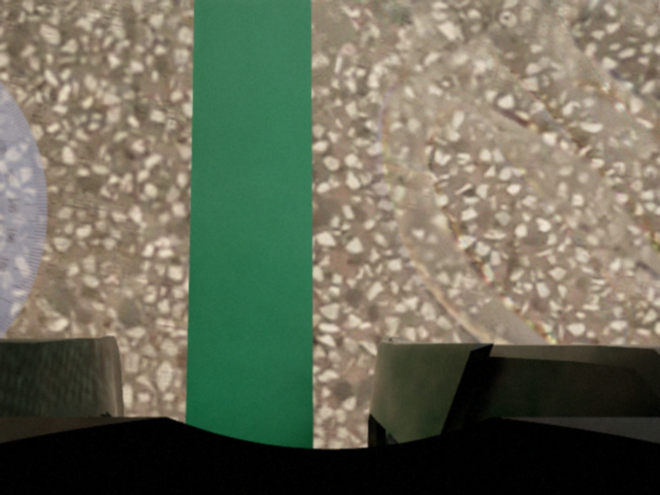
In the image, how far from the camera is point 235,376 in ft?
0.30

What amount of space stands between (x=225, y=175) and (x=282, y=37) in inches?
0.82

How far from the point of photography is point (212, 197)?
0.10 metres

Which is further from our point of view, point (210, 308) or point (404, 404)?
point (210, 308)

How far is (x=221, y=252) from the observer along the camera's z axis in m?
0.10

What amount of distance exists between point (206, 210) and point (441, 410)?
5.7 cm

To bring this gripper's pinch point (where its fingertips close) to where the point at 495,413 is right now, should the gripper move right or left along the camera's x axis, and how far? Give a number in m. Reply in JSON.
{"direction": "right", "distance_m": 0.020}

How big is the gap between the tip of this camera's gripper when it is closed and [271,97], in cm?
3.8

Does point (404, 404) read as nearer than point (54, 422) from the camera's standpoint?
No

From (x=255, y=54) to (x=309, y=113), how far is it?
0.035ft

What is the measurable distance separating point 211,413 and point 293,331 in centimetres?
1.4

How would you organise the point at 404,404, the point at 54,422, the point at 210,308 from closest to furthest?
the point at 54,422 → the point at 404,404 → the point at 210,308

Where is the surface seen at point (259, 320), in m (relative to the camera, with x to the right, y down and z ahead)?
(-0.009, 0.009, 0.095)

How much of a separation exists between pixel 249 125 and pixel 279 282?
0.02m

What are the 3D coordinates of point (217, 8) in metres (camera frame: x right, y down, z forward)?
(-0.015, -0.032, 0.100)

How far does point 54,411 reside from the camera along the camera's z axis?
7.4 cm

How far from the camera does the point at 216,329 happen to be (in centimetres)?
9.4

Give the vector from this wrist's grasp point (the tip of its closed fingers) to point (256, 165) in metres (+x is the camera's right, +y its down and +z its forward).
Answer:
(0.002, -0.029, 0.000)

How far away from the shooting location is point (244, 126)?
0.10 meters

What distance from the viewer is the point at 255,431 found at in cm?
9.2

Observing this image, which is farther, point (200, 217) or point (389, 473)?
point (200, 217)

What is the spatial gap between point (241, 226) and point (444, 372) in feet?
0.18

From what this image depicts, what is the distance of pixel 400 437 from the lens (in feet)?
0.21

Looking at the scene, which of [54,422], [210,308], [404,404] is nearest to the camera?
[54,422]

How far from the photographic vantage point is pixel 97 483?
0.02 meters

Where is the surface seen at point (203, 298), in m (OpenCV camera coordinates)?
(-0.016, 0.006, 0.094)
